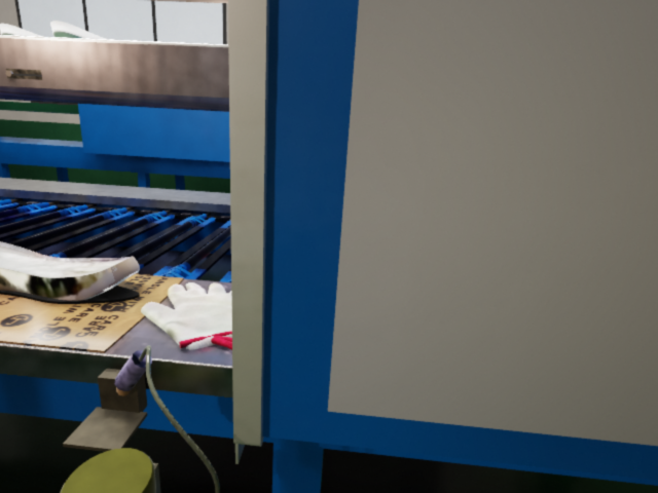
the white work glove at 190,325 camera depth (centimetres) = 48.5
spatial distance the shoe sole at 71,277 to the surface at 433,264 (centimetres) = 50.0
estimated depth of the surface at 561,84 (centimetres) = 26.9
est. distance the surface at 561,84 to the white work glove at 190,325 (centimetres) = 46.0
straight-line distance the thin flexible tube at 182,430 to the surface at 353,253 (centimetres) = 21.9
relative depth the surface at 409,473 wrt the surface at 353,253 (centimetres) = 95.2
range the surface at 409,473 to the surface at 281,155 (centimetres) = 130.9
